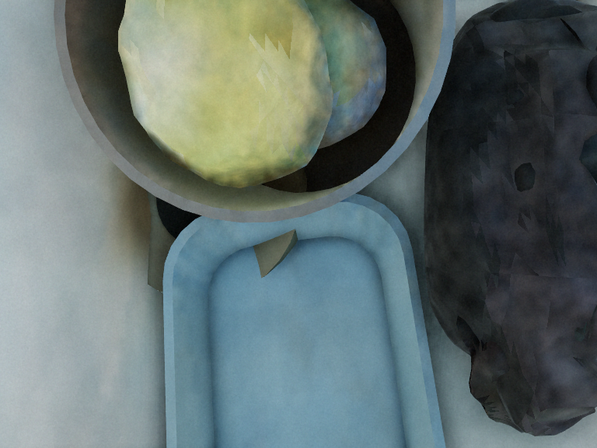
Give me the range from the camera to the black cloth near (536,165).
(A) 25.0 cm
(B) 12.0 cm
(B)

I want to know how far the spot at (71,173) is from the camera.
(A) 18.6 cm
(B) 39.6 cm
(A)

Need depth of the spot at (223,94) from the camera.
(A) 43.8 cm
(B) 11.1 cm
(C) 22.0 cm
(B)

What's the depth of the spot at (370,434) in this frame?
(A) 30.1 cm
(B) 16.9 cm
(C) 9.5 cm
(B)

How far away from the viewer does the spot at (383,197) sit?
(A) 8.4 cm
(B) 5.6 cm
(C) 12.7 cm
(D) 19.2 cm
(D)

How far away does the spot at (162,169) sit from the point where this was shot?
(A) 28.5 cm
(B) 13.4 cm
(B)

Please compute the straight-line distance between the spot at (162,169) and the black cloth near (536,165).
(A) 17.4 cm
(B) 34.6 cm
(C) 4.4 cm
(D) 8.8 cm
(D)

